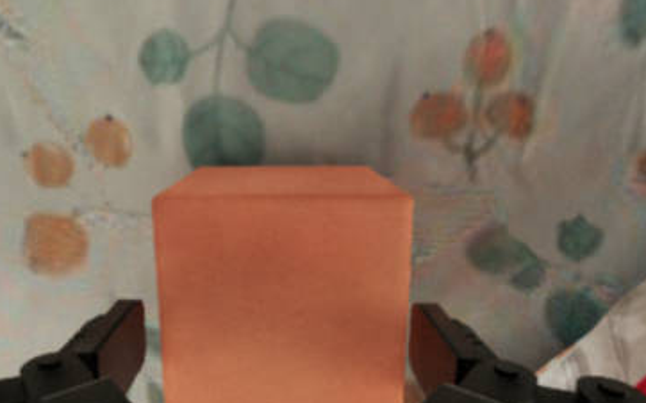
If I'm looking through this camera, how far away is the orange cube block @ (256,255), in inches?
4.8 in

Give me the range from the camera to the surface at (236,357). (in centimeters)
12.8 cm

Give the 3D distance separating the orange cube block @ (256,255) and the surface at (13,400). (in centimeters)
6.4 cm

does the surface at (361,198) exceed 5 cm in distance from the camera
yes

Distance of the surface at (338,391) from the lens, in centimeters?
13.3 cm

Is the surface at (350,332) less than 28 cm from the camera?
yes

